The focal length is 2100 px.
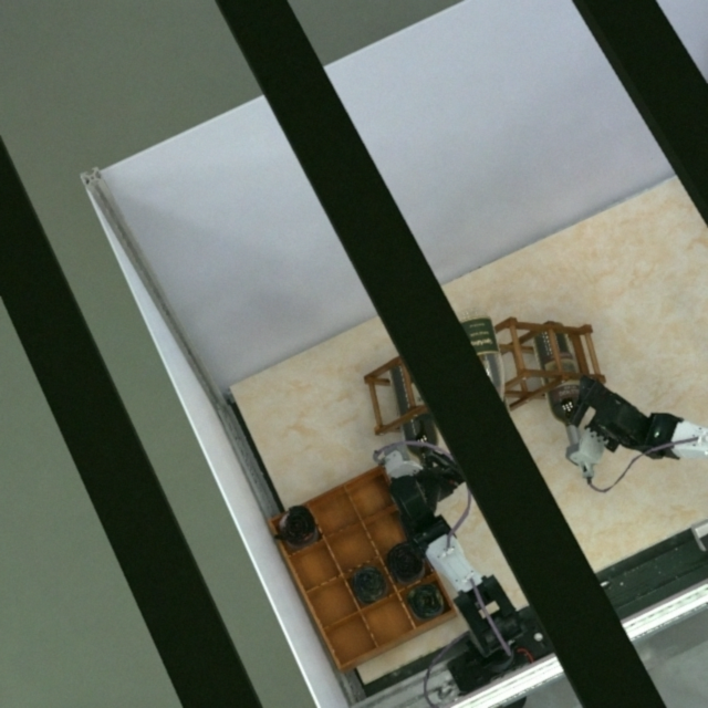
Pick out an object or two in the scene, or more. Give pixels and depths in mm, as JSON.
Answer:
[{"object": "brown wooden wine rack", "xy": [516, 340], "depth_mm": 4214}, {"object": "dark rolled tie", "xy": [377, 591], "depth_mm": 4253}, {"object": "dark rolled cloth", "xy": [430, 607], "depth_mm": 4228}]

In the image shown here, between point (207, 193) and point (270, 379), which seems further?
point (270, 379)

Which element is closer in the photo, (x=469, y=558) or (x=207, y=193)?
(x=207, y=193)

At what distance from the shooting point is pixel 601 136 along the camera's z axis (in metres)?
4.230

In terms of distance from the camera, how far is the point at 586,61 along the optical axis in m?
3.899

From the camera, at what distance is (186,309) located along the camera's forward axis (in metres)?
4.076

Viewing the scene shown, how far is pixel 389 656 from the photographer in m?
4.260

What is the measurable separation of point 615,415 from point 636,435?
0.061 metres

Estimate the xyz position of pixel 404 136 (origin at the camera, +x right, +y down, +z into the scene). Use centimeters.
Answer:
(9.2, -39.7, 383.9)

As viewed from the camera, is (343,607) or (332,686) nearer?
(332,686)

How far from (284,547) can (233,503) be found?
3.244ft

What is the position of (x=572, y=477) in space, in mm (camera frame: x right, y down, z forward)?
(452, 255, 4344)

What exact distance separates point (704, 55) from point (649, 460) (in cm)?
84.0

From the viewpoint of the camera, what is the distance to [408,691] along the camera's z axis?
13.868 ft

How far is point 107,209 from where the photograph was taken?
140.23 inches

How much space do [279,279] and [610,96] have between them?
737 millimetres

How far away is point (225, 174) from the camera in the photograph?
3.666 m

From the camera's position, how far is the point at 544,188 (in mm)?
4335
